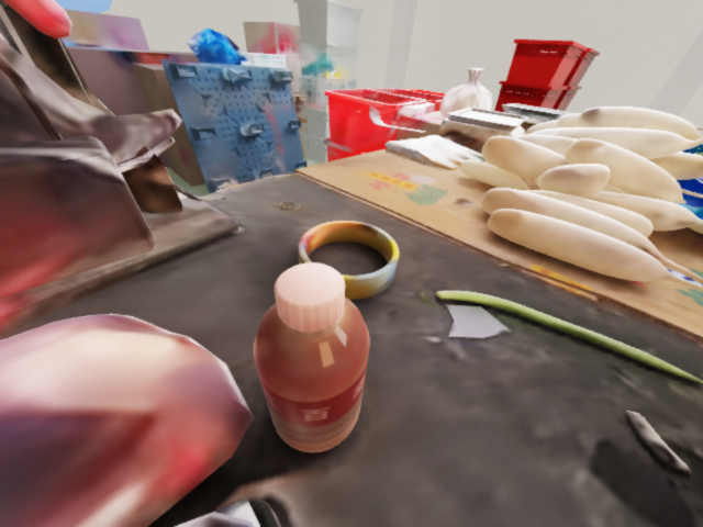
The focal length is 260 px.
From where the picture was taken, the reddish-brown bottle seen at (311, 369) is about 6 in away.
The Euclidean distance from the white radish seen at (636, 169) to the long green bean seen at (602, 338) measures 16 in.
Seen from the camera, the long green bean seen at (602, 338) lies at a depth of 12 in.
